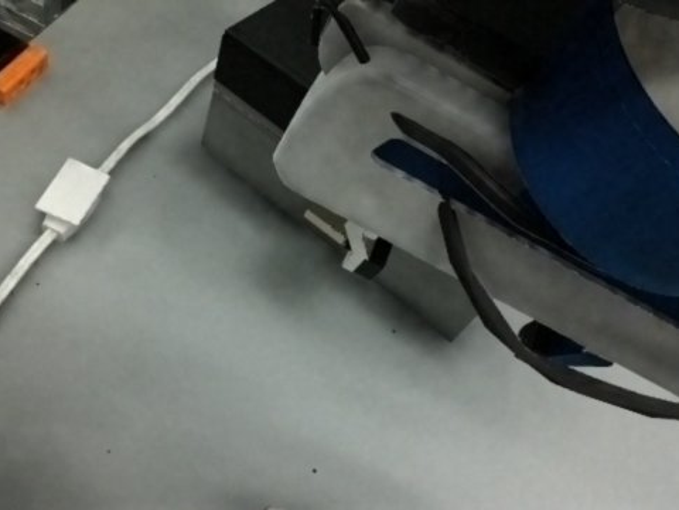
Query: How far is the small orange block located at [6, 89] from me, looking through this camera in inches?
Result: The camera is 19.7 inches from the small orange block located at [6, 89].
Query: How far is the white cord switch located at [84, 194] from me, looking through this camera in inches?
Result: Roughly 18.1 inches.
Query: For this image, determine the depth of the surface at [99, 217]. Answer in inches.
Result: The depth is 19.0 inches.
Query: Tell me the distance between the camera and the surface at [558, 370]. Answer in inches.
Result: That's 9.4 inches.
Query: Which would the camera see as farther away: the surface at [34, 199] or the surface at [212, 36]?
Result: The surface at [212, 36].
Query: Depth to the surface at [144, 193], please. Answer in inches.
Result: The camera is 20.0 inches from the surface at [144, 193].
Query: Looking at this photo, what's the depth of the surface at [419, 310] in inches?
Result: Estimated at 20.4 inches.
